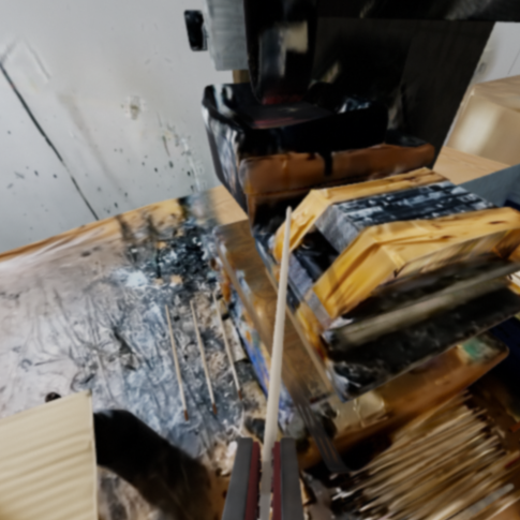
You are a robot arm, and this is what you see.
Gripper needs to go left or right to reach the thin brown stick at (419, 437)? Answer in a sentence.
Relative to my fingers, the thin brown stick at (419, 437) is on my right.
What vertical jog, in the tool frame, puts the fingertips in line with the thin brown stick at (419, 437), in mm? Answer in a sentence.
The up/down offset of the thin brown stick at (419, 437) from the tool axis, in the tool frame, is 157 millimetres down.
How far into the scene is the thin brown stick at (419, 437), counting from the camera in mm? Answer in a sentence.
By my estimate, the thin brown stick at (419, 437) is 305 millimetres from the camera.
